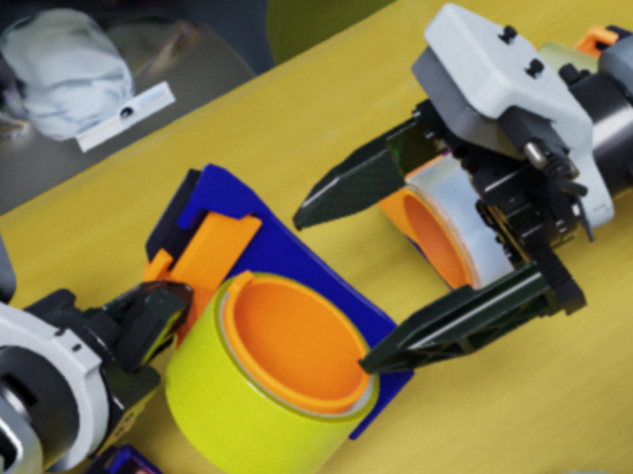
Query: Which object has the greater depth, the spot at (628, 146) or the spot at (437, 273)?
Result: The spot at (437, 273).
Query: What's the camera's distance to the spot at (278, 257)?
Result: 0.472 m.
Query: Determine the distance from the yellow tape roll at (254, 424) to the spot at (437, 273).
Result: 0.248 m.
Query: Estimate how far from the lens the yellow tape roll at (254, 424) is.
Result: 0.390 m.
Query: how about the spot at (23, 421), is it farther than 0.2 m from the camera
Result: Yes.
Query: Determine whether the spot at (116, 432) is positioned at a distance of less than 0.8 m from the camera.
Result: Yes.
